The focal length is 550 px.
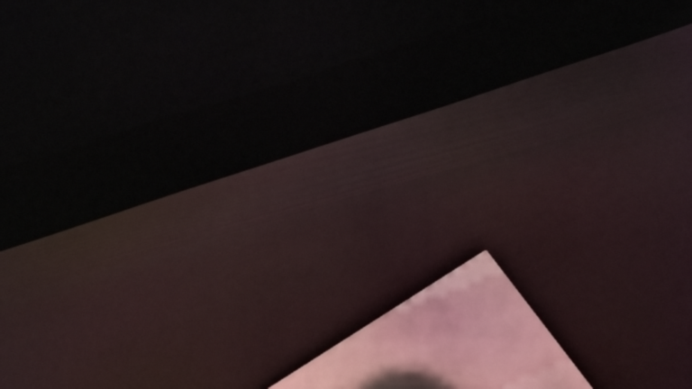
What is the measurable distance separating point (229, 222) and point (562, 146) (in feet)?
0.51

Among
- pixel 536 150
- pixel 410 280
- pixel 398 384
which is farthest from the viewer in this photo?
pixel 536 150

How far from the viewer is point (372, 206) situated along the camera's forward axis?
0.802 feet

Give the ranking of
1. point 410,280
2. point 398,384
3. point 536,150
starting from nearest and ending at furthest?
point 398,384
point 410,280
point 536,150

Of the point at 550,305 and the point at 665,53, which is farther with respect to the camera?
the point at 665,53

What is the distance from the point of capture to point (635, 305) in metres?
0.22

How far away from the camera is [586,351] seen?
216 millimetres

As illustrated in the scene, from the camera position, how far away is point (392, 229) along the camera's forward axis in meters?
0.24

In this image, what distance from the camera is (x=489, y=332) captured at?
0.703 ft

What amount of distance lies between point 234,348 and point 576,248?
0.483ft

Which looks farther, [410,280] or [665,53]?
[665,53]

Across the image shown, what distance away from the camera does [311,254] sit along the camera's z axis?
0.24 meters

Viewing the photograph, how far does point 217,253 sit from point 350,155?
74 millimetres

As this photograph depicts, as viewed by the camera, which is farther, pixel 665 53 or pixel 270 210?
pixel 665 53

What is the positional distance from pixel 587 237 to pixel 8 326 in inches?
9.66

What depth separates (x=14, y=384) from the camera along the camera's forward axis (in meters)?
0.22

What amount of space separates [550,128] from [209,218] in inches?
6.34

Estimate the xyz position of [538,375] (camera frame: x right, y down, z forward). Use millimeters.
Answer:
(72, 68, 207)

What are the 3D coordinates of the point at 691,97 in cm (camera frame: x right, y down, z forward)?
(16.3, -4.6, 26.1)

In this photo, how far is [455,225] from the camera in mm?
239

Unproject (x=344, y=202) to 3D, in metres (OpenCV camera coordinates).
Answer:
(-0.001, 0.003, 0.246)

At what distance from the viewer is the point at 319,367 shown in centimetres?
21.1
